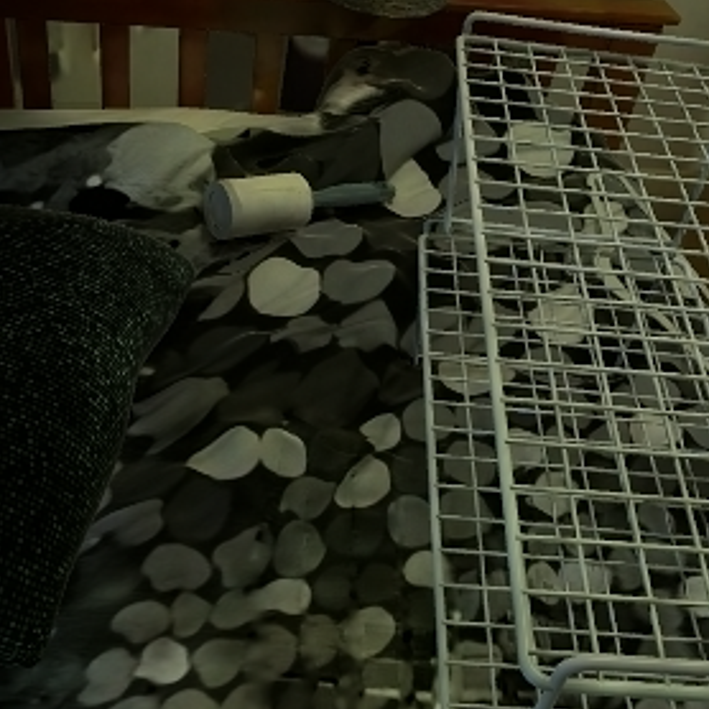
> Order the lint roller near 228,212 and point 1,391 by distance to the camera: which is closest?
Point 1,391.
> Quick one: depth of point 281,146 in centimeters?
122.6 centimeters.
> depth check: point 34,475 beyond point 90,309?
Nope.
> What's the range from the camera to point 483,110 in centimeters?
135.5 centimeters.
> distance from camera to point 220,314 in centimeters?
99.5 centimeters.
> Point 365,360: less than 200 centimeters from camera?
Yep.
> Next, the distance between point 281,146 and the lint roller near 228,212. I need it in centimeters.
21.6 centimeters.
